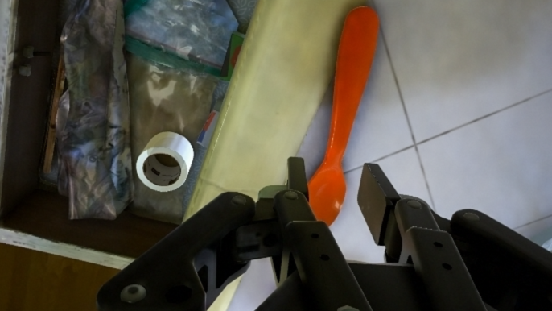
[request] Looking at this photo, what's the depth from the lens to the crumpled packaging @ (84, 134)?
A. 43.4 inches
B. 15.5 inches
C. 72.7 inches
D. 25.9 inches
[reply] B
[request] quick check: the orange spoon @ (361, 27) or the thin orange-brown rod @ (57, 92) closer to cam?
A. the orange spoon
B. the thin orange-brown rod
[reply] A
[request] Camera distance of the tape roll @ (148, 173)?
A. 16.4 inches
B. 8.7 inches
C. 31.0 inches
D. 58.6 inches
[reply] A
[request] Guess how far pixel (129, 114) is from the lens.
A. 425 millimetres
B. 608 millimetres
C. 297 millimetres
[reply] A
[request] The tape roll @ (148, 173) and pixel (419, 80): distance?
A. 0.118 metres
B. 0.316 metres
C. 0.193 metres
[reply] B
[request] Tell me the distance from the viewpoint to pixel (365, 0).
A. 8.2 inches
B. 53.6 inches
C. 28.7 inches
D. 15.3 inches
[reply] A
